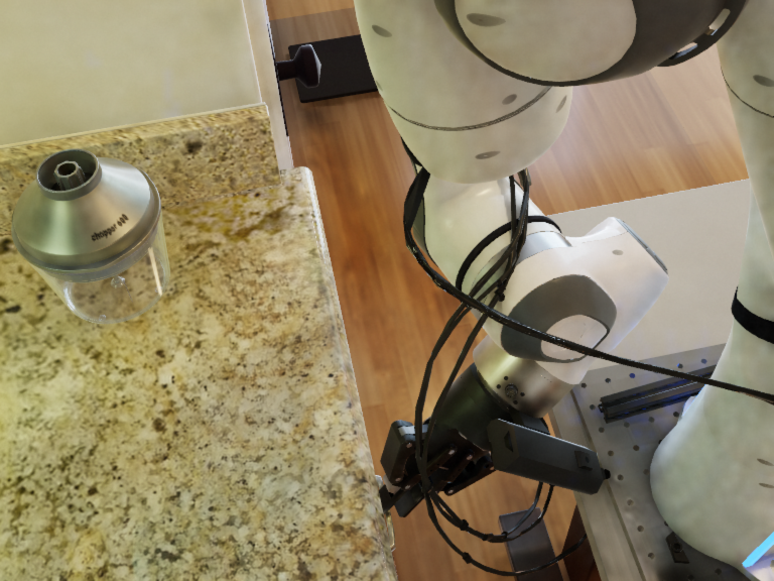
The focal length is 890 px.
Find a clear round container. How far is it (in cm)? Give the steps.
Pixel: (105, 302)
Opposite edges: (60, 298), (168, 256)
Apparent span = sqrt((168 - 60)^2 + (298 - 256)^2) = 116 px
Real span ≈ 10.8 cm
Depth = focal length * real span / apparent span = 890 * 10.8 / 116 = 82.9 cm
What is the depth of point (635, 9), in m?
0.31
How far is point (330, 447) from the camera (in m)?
0.80
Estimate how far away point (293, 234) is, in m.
0.96
